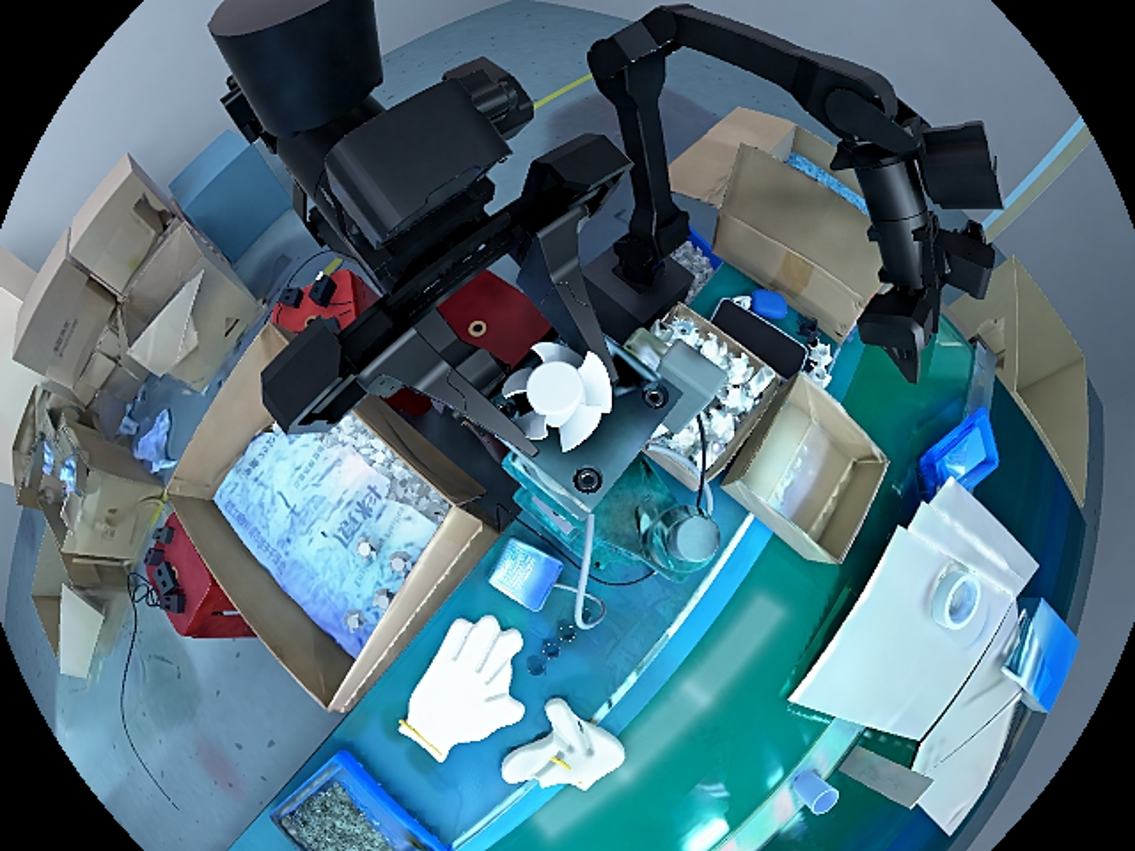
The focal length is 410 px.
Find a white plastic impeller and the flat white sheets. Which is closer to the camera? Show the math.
White plastic impeller: pixel (579, 390), depth ≈ 16.5 cm
Flat white sheets: pixel (873, 671), depth ≈ 42.2 cm
Compare the depths: 16.5 < 42.2
Closer to the camera: white plastic impeller
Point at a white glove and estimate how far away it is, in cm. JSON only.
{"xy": [467, 711], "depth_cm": 45.1}
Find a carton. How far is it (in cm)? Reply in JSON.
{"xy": [176, 334], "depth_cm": 107.0}
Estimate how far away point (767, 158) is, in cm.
42.0
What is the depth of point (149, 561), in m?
0.71
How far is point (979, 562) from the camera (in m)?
0.42
